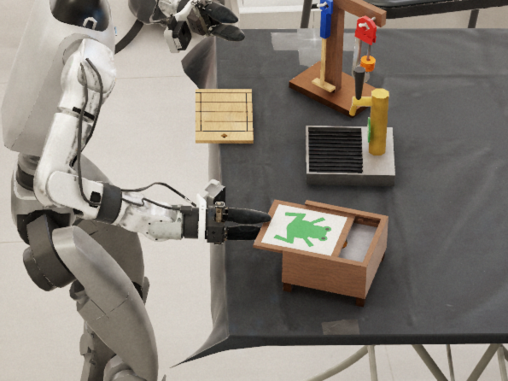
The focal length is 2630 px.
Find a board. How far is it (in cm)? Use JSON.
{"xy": [234, 116], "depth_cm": 479.5}
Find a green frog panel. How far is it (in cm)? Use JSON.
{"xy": [298, 225], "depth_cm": 442.5}
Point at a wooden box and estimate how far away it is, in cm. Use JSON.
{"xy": [355, 257], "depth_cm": 438.3}
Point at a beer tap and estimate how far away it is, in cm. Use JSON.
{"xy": [383, 148], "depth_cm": 468.2}
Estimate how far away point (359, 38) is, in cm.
469.6
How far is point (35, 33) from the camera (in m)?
4.46
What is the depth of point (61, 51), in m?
4.40
